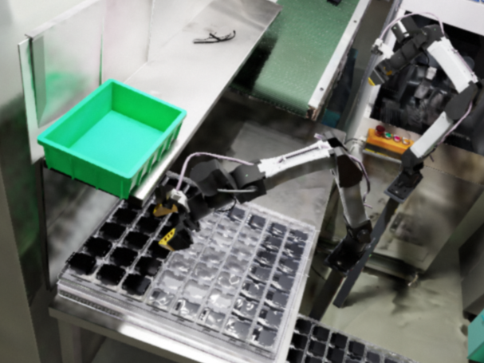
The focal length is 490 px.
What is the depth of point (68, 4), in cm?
87.4
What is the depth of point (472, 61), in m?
2.131
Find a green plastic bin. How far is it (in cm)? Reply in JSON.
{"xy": [147, 124], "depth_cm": 102.9}
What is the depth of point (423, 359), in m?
2.256
